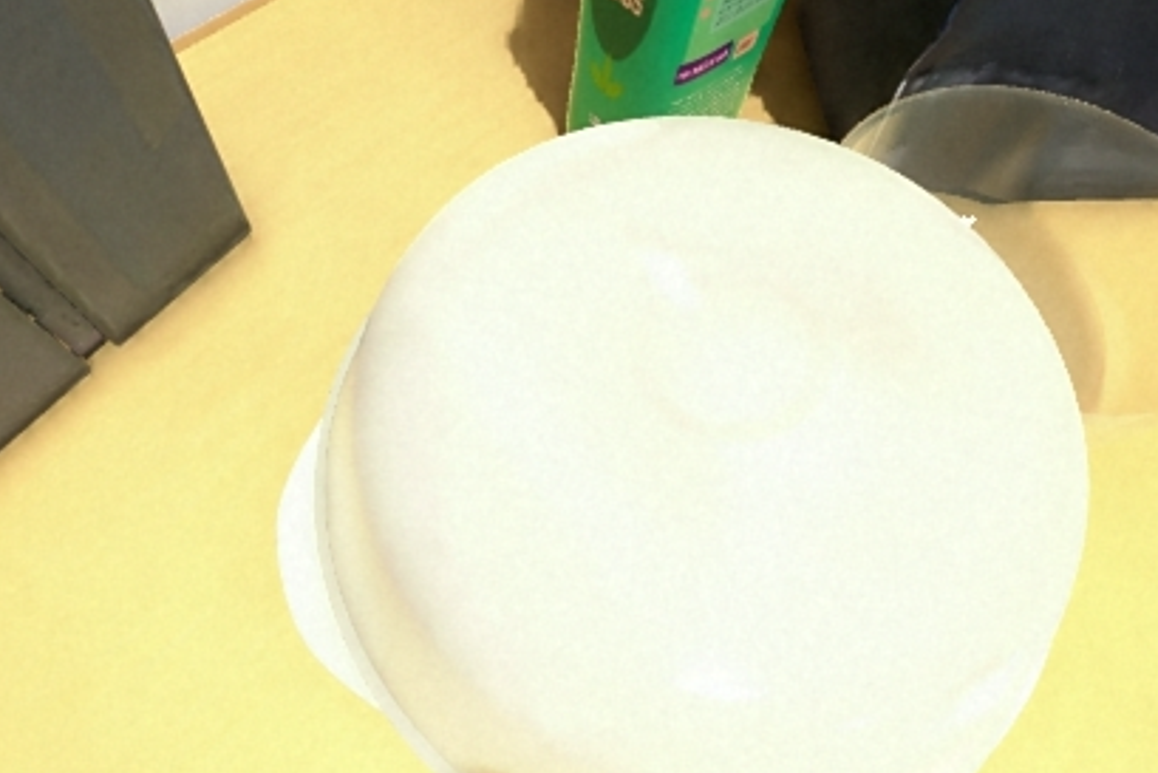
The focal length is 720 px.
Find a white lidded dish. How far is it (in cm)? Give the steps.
Location: (805, 587)
Endpoints: (362, 321), (1028, 676)
Size in the image = √((1028 − 362)² + (676 − 321)²) = 755 px
Real size ≈ 15.3 cm
Distance from the camera = focal length × real size / size in the image = 720 × 15.3 / 755 = 14.6 cm
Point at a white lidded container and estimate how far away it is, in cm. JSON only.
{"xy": [293, 536], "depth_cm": 20.6}
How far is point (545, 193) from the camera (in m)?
0.184
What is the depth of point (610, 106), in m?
0.330
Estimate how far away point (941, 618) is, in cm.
13.4
